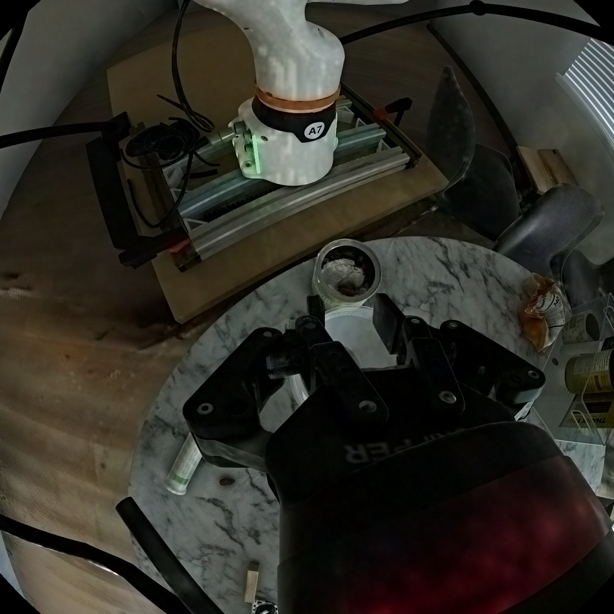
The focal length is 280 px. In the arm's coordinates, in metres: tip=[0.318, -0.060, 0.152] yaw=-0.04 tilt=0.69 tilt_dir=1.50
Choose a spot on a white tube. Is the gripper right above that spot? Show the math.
White tube: at (191, 453)
Spot straight below the gripper: (314, 346)
Error right in the picture ~ -0.164 m
Error up in the picture ~ -0.141 m
Picture right, in the arm's axes = (cos(yaw), sin(yaw)) = (cos(-0.04), sin(-0.04)) = (0.999, -0.040)
Picture up, in the arm's axes = (-sin(yaw), cos(yaw)) = (0.040, 0.999)
Move = error right * picture right + error up * picture up = -0.164 * (0.999, -0.040) + (-0.141) * (0.040, 0.999) = (-0.169, -0.134) m
Target = tip + move = (0.318, -0.060) + (-0.169, -0.134) = (0.149, -0.194) m
Distance to move = sqrt((-0.169)**2 + (-0.134)**2) = 0.216 m
Lined up (within 0.02 m)? 0.216 >= 0.02, so no
